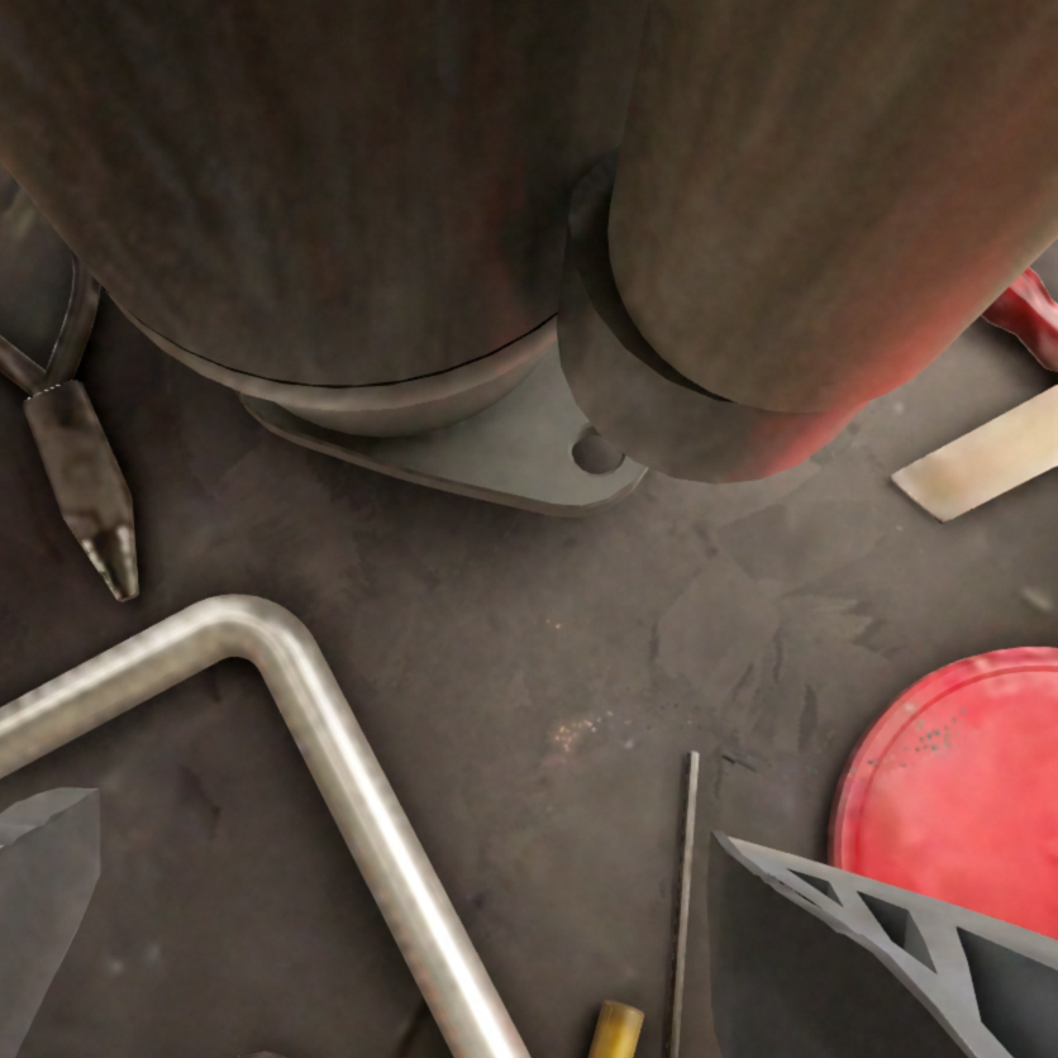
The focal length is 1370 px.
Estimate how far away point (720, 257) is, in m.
0.155
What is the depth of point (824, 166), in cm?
12.5
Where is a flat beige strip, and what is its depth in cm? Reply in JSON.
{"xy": [1000, 456], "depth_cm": 37.1}
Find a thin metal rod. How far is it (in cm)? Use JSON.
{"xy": [673, 1048], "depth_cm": 35.3}
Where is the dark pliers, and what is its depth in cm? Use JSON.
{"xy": [79, 479], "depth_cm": 38.0}
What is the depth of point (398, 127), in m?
0.161
